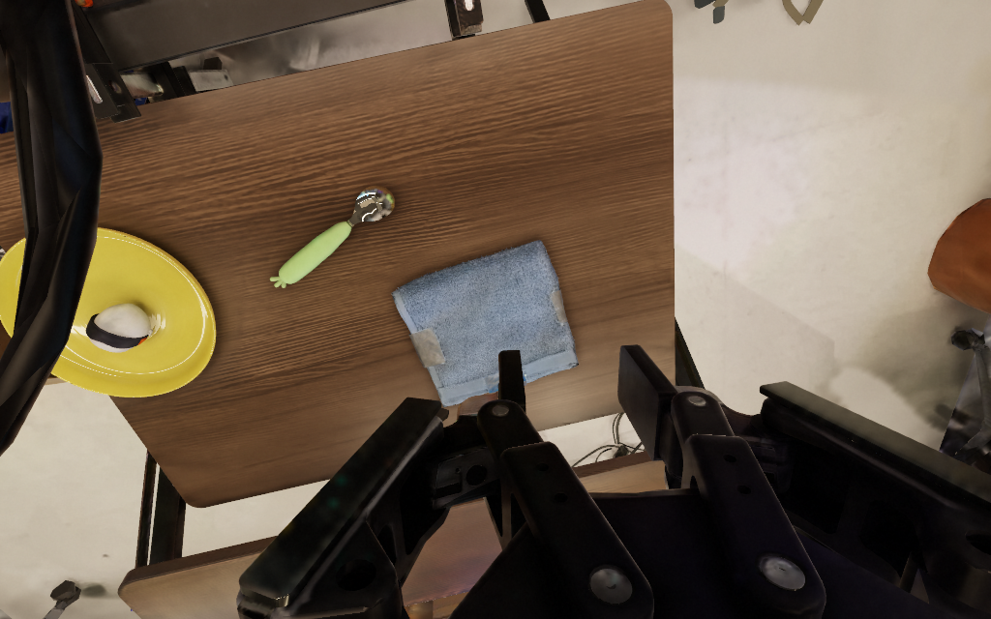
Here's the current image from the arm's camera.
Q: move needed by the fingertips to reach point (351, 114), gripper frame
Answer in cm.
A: Left by 14.4 centimetres, then up by 9.7 centimetres, then forward by 30.5 centimetres.
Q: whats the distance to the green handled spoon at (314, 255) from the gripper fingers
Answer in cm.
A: Approximately 35.5 centimetres.
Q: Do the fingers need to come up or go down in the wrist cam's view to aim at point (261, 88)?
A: Up.
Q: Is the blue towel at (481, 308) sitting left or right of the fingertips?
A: Left.
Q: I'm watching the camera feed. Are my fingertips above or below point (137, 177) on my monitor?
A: Below.
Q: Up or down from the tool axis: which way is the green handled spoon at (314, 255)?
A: Down.
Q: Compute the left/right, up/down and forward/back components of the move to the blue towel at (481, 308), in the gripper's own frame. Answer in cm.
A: Left by 3.3 centimetres, then down by 9.4 centimetres, then forward by 33.4 centimetres.
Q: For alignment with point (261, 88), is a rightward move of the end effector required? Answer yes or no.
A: No.
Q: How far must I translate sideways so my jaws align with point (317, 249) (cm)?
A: Left by 18.6 centimetres.
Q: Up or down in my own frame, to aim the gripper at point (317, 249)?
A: Down.
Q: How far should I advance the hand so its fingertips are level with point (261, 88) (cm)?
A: Approximately 29.5 centimetres.
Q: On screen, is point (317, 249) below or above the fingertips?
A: Above.
